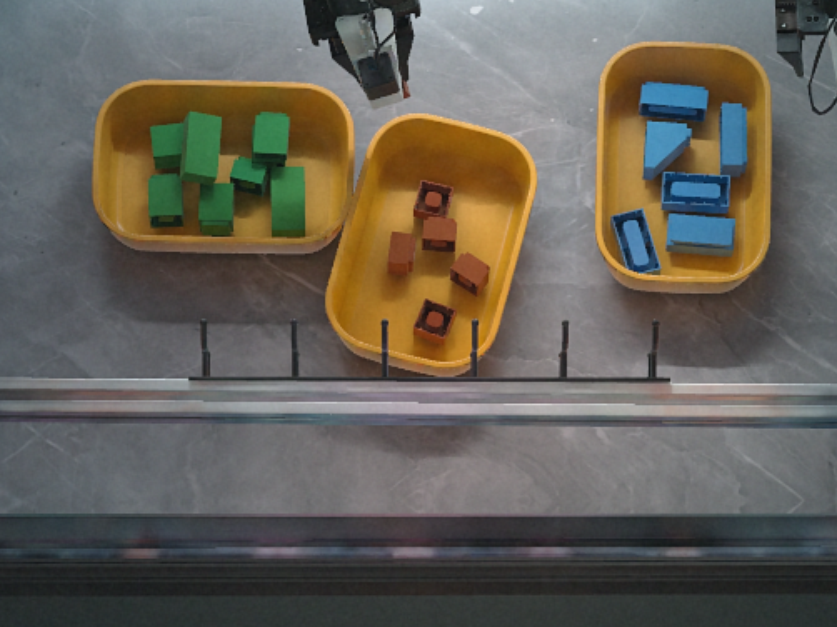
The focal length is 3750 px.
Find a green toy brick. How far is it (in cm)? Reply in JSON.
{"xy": [214, 200], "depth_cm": 355.9}
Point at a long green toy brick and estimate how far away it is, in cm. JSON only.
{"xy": [292, 199], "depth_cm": 357.0}
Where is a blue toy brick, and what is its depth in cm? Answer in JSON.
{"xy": [696, 102], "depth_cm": 360.3}
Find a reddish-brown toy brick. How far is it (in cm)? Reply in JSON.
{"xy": [466, 269], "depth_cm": 354.1}
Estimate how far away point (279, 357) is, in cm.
354.4
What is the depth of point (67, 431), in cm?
351.6
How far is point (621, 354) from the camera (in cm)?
355.2
